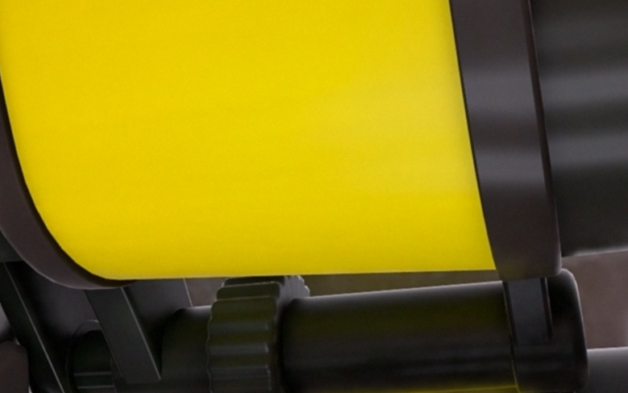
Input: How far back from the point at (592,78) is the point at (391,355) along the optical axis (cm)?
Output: How much farther the point at (391,355) is than the point at (592,78) from the camera: 4.1 cm.
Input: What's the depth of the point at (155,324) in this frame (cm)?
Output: The camera is separated from the point at (155,324) by 12.1 cm.
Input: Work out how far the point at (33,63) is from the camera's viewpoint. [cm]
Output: The point at (33,63) has a depth from the camera of 9.0 cm.
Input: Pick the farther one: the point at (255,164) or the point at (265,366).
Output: Ranking the point at (255,164) and the point at (265,366) by depth, the farther comes out as the point at (265,366).
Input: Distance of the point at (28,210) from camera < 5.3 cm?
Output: nope
